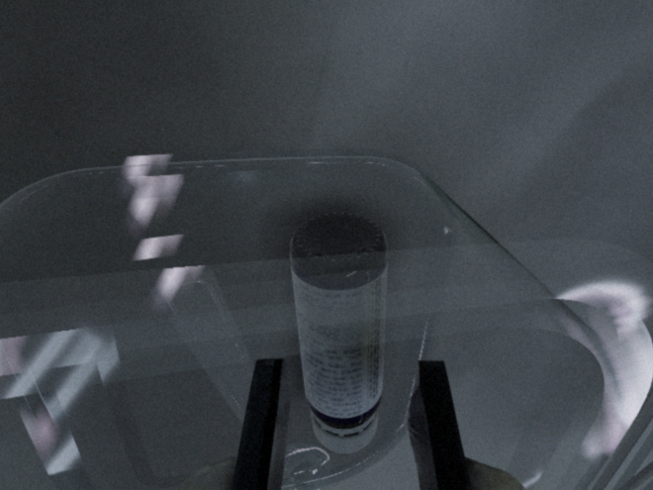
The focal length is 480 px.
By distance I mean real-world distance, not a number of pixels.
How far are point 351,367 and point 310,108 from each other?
0.219ft

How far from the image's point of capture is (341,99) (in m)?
0.11

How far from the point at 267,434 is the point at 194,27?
86mm

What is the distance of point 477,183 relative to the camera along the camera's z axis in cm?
13.3

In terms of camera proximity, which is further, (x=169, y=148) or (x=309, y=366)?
(x=309, y=366)

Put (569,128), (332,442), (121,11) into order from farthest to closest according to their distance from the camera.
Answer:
(332,442) > (569,128) > (121,11)

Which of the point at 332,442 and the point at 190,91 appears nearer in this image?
the point at 190,91

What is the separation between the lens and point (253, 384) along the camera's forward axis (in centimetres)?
11.7

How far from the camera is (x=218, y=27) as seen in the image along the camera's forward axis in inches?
3.74

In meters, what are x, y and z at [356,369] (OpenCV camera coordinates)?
(0.008, 0.033, 0.127)

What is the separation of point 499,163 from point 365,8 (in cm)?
5.8

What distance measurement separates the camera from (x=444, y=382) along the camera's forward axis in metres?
0.12

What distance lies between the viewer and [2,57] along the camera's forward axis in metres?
0.09

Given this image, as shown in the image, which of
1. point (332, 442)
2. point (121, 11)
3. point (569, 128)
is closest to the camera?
point (121, 11)

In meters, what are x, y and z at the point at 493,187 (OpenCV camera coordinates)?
(0.048, -0.017, 0.135)

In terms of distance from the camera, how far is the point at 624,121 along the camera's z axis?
132mm

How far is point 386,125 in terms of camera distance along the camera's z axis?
116 millimetres

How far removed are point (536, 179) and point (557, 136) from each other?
0.045 ft

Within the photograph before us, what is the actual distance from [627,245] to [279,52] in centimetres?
13.8

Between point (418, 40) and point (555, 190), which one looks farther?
point (555, 190)

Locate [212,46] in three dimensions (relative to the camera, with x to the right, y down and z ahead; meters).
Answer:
(-0.023, -0.041, 0.097)

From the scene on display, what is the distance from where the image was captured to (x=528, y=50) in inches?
4.45
